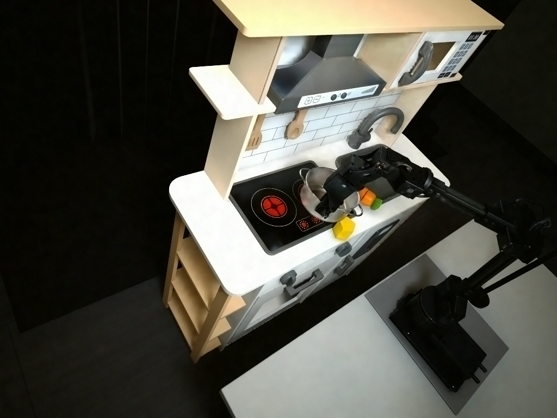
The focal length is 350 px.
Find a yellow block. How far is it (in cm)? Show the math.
Position in the image: (342, 227)
Endpoints: (335, 238), (351, 220)
Span in pixels = √((351 - 335)² + (238 - 220)²) = 24 px
Physical span ≈ 5.4 cm
Distance from the camera = focal length × physical span / span in pixels = 350 × 5.4 / 24 = 78.8 cm
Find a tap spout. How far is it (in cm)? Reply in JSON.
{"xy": [400, 121], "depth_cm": 98.5}
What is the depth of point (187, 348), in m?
1.080
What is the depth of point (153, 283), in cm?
116.7
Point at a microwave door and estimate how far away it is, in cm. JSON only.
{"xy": [427, 55], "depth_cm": 66.8}
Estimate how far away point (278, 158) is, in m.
0.893
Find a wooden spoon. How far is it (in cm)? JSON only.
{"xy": [296, 128], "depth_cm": 79.4}
